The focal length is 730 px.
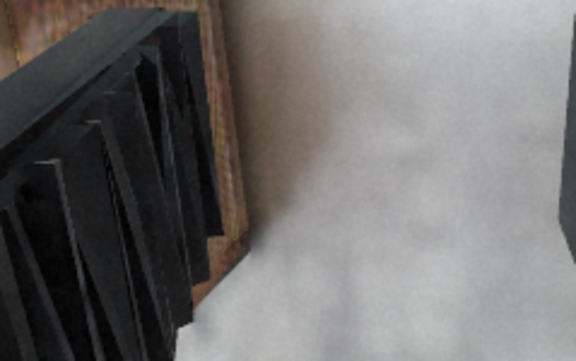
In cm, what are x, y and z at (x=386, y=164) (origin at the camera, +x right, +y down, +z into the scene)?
(3.7, -0.6, 26.7)

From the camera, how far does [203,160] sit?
3.34 inches

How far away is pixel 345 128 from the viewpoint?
26.8 cm

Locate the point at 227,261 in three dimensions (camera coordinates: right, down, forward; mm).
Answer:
(-21, 30, 282)

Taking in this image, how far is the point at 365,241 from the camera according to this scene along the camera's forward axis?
0.28m

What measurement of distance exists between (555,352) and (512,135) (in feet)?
0.29

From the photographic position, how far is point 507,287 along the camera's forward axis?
265 millimetres

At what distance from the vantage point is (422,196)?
0.27 m

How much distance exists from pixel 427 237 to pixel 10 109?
0.745 feet

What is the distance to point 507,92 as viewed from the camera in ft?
0.79

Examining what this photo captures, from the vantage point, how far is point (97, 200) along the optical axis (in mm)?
56

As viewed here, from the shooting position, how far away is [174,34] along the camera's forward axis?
0.242 ft

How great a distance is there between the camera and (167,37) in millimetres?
74

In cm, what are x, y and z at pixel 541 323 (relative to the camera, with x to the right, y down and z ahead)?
(9.5, 5.4, 26.5)
